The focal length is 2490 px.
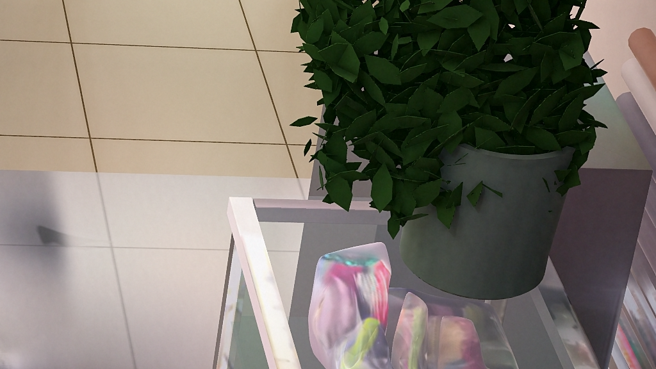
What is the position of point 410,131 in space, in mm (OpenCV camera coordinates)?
(110, -71, 3330)

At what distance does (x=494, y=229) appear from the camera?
3.411 m

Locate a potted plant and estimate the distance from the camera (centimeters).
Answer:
[478, 184], 337.3 centimeters

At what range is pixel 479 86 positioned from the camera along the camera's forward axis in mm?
3314

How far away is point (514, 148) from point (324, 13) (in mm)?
335

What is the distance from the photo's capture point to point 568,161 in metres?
3.403

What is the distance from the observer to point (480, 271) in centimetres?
345.1

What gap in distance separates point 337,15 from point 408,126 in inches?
7.12

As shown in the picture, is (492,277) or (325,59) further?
(492,277)

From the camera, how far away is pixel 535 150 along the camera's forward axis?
339.2cm

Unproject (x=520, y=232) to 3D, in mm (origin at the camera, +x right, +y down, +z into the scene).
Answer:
(265, 67, 3424)

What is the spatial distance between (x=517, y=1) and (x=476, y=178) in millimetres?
267

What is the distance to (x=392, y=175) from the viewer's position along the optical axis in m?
3.354

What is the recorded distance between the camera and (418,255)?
137.36 inches

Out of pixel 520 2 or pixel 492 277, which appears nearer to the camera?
pixel 520 2

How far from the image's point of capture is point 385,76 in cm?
327.3

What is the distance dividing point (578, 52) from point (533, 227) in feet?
0.885
